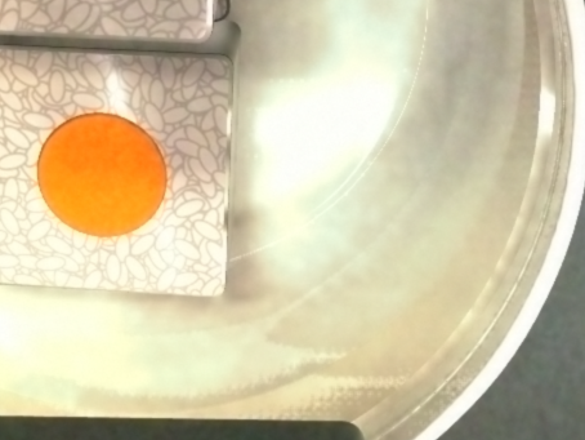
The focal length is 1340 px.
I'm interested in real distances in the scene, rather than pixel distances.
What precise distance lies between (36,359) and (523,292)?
0.08 m

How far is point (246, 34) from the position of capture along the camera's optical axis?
20.5 centimetres

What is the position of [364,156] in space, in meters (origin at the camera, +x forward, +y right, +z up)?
(0.213, 0.011, 0.010)

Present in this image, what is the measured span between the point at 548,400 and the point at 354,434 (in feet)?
0.40

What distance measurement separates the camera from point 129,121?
18.8cm

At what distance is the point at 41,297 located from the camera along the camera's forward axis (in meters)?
0.22

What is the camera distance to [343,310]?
0.21 m

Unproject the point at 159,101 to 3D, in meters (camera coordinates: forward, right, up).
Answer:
(0.187, -0.019, 0.016)

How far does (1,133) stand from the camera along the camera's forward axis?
0.621 ft

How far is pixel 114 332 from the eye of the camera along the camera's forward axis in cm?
21.9

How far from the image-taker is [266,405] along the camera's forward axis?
19.5 centimetres

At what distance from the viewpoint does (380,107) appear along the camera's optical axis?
0.687 feet

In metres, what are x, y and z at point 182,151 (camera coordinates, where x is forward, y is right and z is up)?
(0.190, -0.016, 0.010)

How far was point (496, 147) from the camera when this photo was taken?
0.19m
